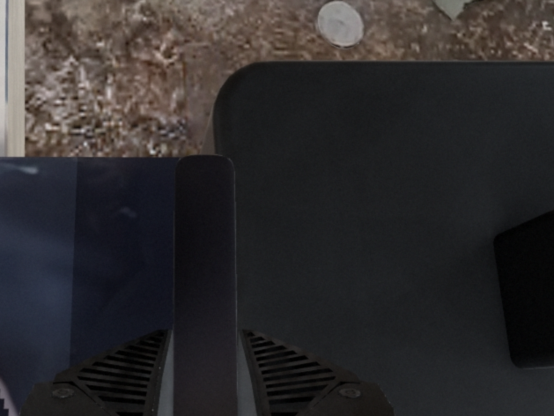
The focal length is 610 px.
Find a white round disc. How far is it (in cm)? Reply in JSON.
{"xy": [336, 14], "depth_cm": 106.1}
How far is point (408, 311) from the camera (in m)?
0.648
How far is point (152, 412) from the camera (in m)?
0.126
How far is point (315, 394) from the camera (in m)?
0.135
